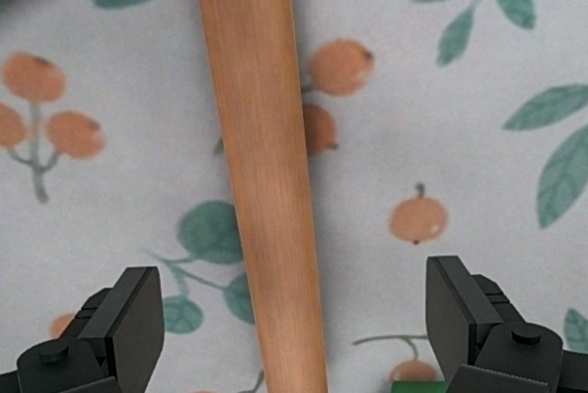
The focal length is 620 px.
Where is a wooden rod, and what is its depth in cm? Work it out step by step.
Pixel: (271, 184)
Endpoints: (217, 109), (300, 95)
Apparent size = sqrt((300 - 217)^2 + (109 - 95)^2) = 84 px
Actual size: about 2.7 cm
Depth = focal length * actual size / apparent size = 620 * 2.7 / 84 = 19.9 cm
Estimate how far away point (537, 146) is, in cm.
22.9
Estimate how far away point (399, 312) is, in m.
0.269
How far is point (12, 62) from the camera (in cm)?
20.5
